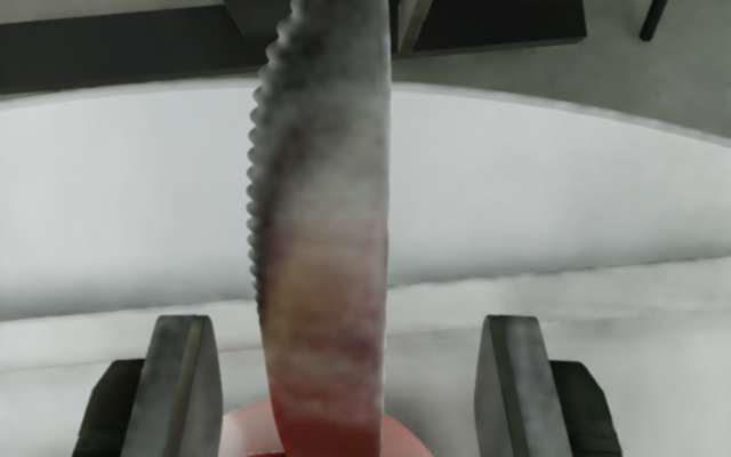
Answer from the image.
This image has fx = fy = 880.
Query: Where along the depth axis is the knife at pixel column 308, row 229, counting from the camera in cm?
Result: 10.2 centimetres
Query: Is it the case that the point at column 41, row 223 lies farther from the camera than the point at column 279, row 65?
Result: Yes
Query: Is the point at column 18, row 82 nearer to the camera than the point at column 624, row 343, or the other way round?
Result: The point at column 624, row 343
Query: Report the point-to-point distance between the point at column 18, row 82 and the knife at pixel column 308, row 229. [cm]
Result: 82.5 centimetres
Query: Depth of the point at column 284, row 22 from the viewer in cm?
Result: 8.1 centimetres
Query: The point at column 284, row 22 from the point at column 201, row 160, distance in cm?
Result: 15.8 centimetres
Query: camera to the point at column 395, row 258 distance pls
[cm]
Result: 23.7 centimetres
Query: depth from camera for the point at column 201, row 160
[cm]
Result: 23.5 centimetres
